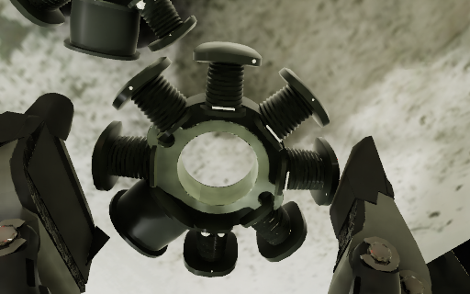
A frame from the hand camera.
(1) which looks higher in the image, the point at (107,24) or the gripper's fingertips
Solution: the point at (107,24)
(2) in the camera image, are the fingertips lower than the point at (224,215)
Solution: no
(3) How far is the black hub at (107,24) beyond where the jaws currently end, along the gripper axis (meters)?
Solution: 0.033 meters
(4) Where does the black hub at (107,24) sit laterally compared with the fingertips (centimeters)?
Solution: 4.1 centimeters to the left
